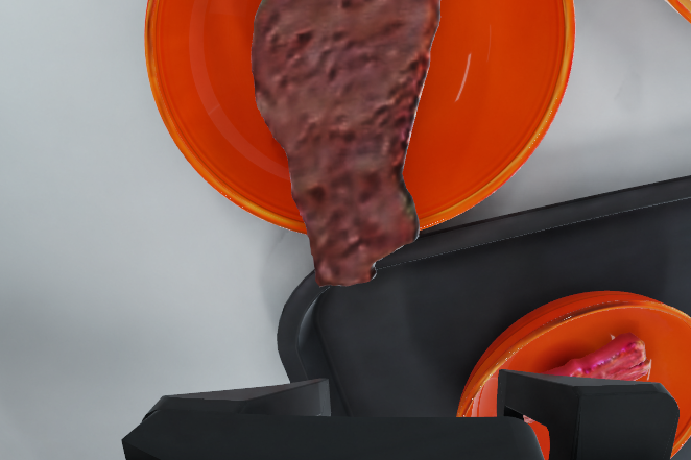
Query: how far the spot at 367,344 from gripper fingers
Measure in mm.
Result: approximately 138 millimeters
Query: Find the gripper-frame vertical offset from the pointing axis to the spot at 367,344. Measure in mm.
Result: down: 35 millimeters
